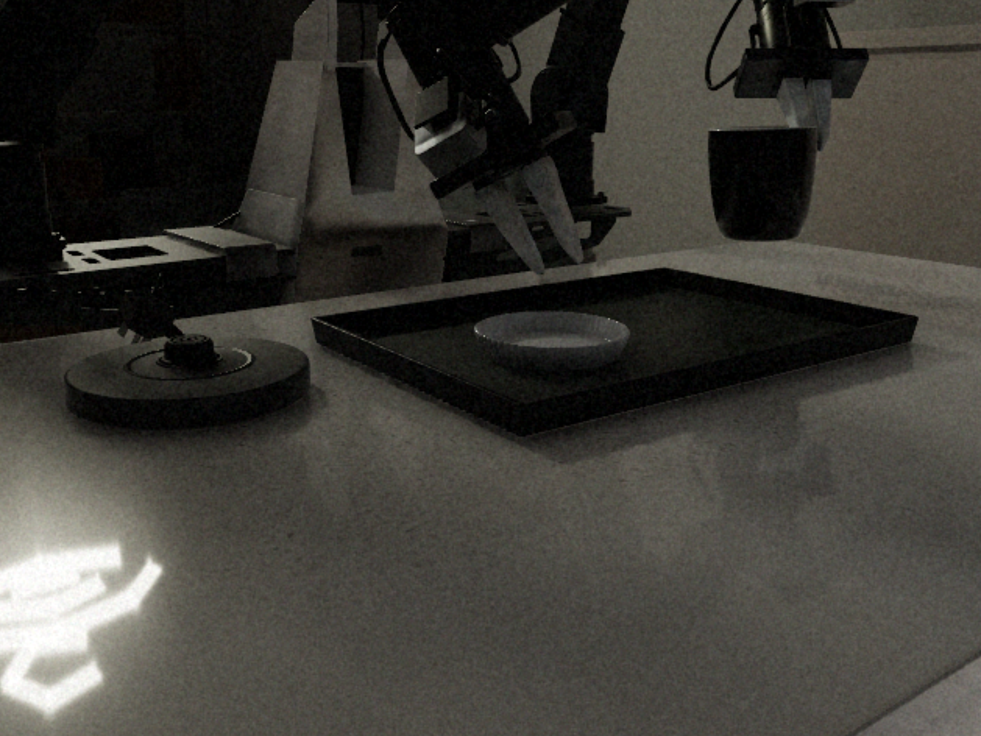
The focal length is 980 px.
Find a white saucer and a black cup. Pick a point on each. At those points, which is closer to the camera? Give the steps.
White saucer: pixel (568, 342), depth ≈ 66.4 cm
Black cup: pixel (774, 161), depth ≈ 82.1 cm
Compare the depths: 66.4 < 82.1
Closer: white saucer
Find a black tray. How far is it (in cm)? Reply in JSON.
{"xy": [687, 339], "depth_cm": 68.5}
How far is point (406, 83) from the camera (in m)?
1.020
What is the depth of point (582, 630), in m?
0.324
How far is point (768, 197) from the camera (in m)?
0.829
